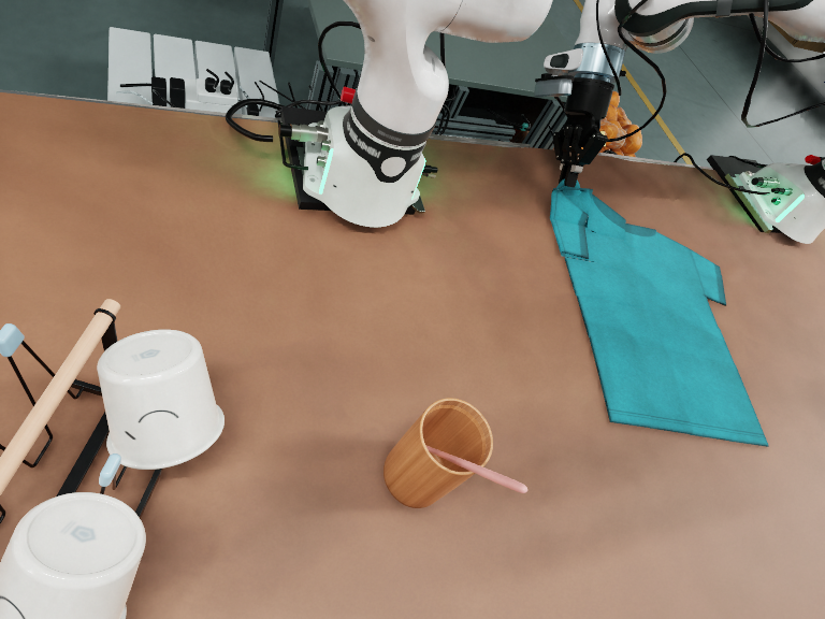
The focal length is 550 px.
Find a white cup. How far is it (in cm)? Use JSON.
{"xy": [186, 421], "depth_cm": 46.3}
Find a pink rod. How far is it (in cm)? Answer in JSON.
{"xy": [452, 459], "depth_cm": 55.6}
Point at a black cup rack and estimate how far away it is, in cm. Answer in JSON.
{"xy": [44, 409], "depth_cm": 39.2}
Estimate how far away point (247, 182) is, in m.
0.81
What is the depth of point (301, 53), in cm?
233.6
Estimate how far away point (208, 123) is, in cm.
85.0
